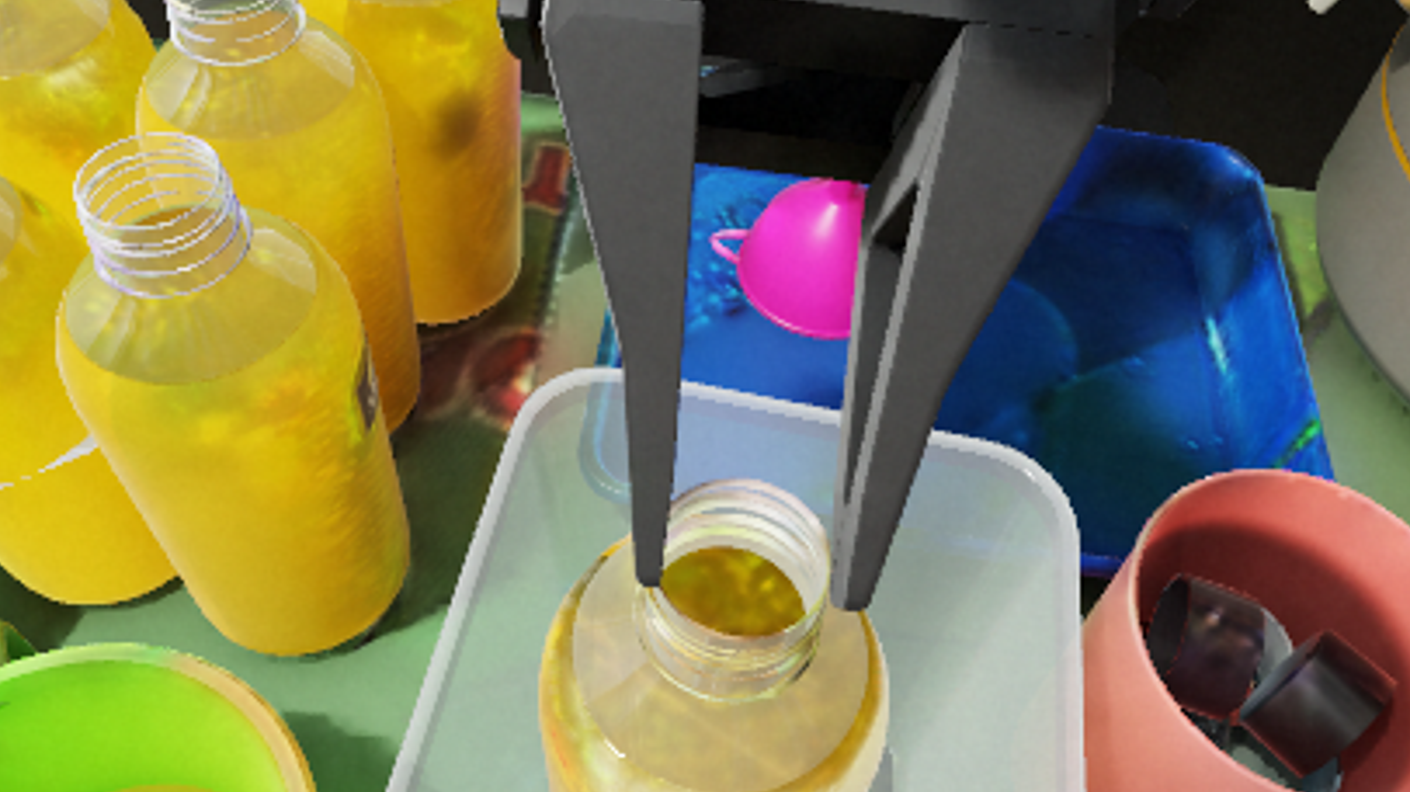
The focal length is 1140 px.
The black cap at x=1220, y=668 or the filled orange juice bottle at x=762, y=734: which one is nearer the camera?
That's the filled orange juice bottle.
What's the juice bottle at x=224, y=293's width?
Probably around 6.1 centimetres.
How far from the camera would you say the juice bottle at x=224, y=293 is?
22.7 centimetres from the camera.
